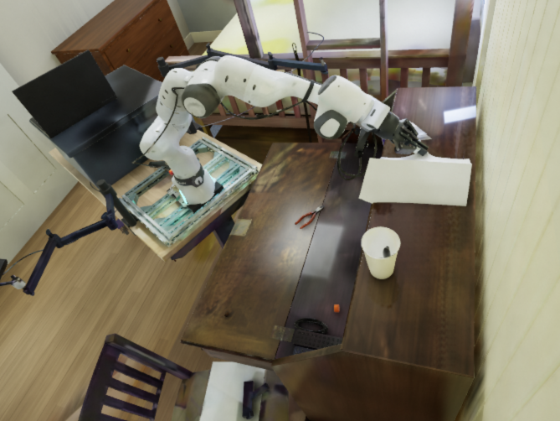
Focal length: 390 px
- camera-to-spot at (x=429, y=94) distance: 1.36 m
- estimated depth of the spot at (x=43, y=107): 1.74 m
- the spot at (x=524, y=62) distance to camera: 0.69 m
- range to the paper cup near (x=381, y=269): 0.89 m
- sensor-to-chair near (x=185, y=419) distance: 1.41 m
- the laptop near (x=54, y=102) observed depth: 1.76 m
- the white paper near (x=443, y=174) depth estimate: 1.03 m
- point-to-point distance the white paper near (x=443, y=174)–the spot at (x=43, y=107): 1.67 m
